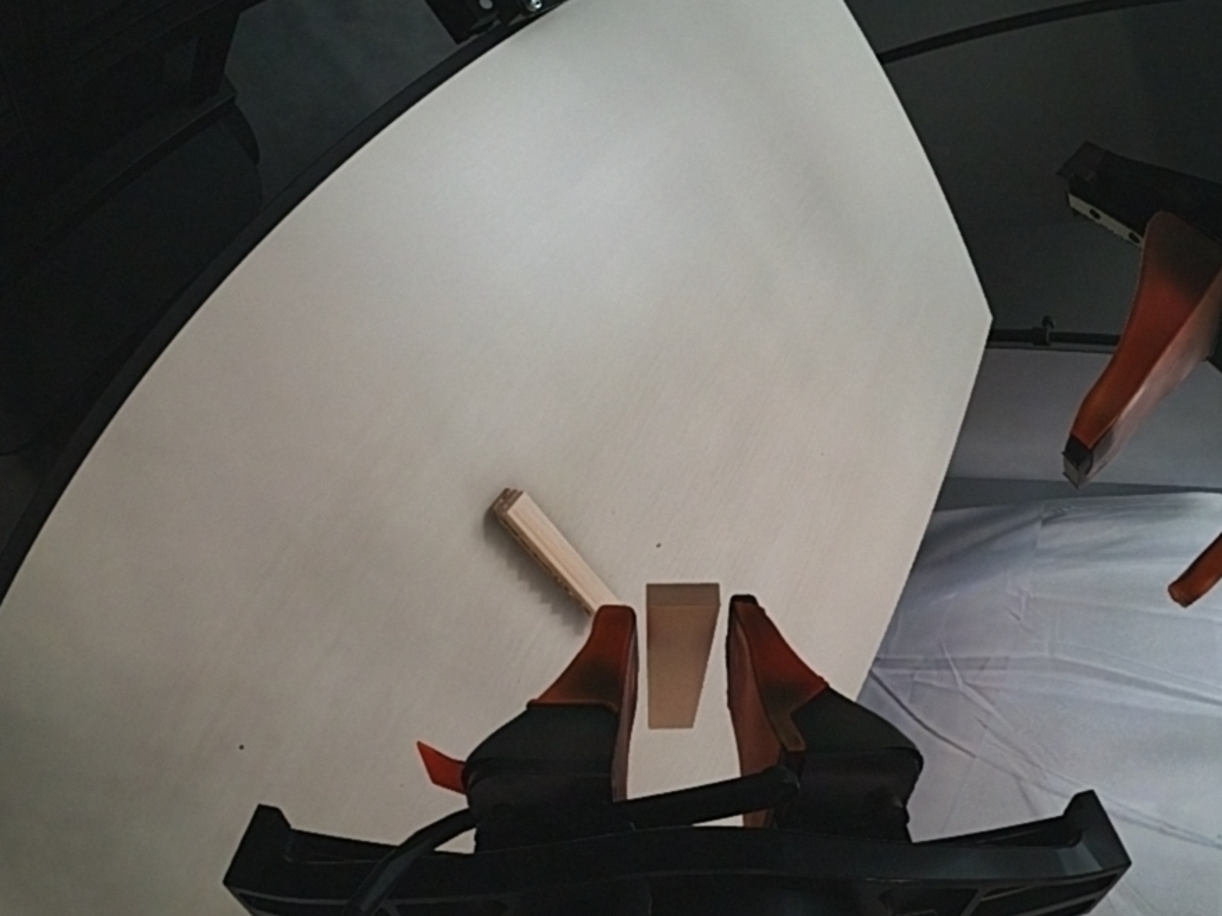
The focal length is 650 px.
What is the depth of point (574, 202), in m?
0.40
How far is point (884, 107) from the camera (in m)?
0.66
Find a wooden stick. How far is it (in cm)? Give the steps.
Location: (674, 665)
Endpoints: (646, 656), (710, 656)
Size in the image = 710 - 646 = 64 px
True size ≈ 1.7 cm
Distance = focal length · true size / size in the image = 650 · 1.7 / 64 = 17.3 cm
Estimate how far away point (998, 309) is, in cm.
112.2
